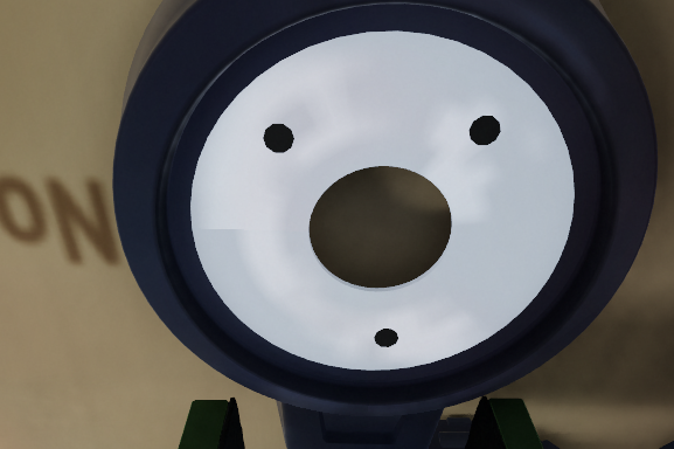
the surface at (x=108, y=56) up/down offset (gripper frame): Up: 7 cm.
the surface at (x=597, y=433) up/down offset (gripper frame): Down: 3 cm.
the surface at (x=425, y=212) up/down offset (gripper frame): Up: 4 cm.
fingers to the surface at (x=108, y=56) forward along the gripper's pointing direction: 2 cm.
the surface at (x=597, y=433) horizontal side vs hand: Right.
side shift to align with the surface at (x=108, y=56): Left: 5 cm.
